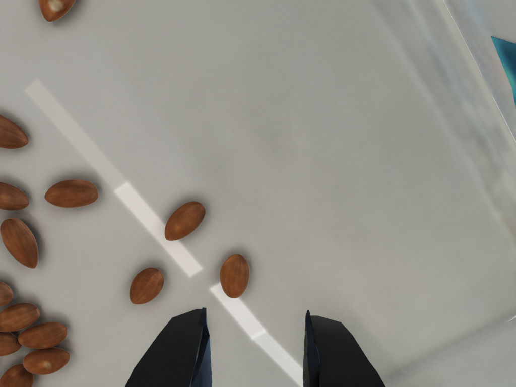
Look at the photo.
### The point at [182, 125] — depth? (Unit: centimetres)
16.3

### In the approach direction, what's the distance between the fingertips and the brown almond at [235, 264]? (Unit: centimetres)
3.9

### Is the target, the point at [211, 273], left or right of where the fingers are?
left

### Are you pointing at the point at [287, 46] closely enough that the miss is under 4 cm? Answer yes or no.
No.

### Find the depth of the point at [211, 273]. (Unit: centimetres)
18.6

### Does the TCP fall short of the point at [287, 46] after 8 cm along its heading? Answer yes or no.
No.

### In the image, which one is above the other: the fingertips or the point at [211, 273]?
The point at [211, 273].

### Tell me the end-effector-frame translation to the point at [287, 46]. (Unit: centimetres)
1.0 right / 8.5 up / 4.6 forward

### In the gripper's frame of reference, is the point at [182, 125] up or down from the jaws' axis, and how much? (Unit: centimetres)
5.8 up

